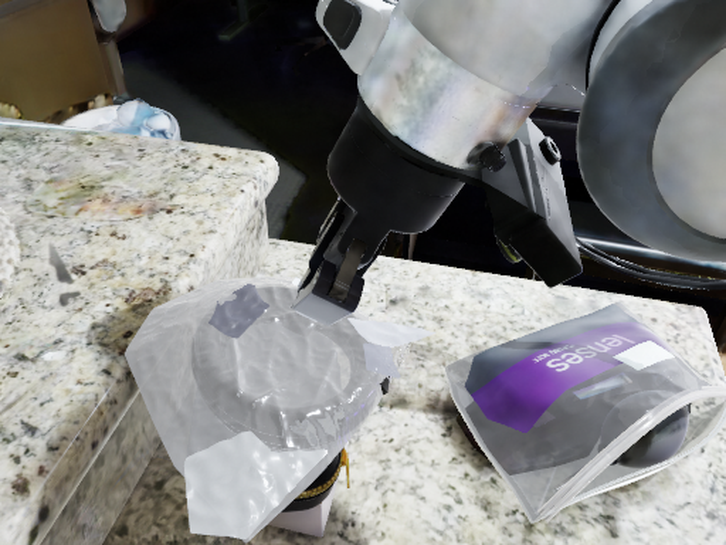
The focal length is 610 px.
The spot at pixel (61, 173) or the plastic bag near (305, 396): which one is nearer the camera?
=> plastic bag near (305, 396)
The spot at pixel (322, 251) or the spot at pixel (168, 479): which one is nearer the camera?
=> spot at pixel (322, 251)
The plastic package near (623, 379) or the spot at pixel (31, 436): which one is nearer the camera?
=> spot at pixel (31, 436)
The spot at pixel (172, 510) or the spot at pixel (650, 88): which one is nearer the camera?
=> spot at pixel (650, 88)
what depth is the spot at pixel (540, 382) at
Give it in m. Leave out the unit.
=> 0.472
